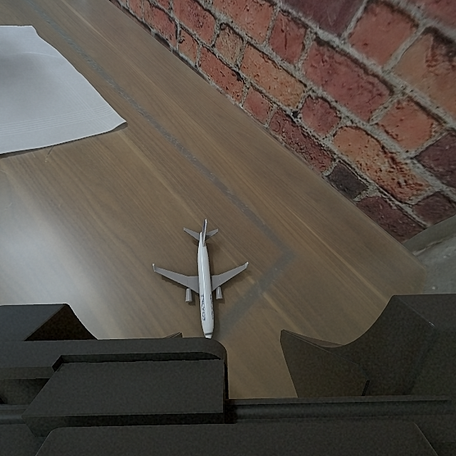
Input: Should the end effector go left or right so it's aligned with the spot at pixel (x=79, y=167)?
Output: left
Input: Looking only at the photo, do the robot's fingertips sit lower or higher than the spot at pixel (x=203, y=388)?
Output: higher
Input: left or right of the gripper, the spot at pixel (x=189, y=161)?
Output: left
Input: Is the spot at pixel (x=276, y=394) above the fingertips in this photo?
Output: no
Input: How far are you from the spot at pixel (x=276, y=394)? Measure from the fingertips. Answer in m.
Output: 0.151
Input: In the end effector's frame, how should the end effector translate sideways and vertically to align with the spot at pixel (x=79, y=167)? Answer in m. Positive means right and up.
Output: (-0.240, 0.104)
